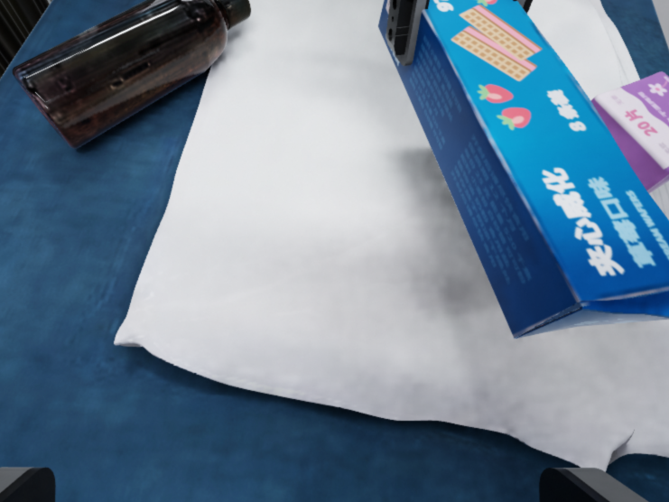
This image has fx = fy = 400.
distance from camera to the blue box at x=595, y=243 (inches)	6.2
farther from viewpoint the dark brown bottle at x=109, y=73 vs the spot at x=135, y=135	spot at x=135, y=135
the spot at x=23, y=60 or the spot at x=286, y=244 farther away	spot at x=23, y=60
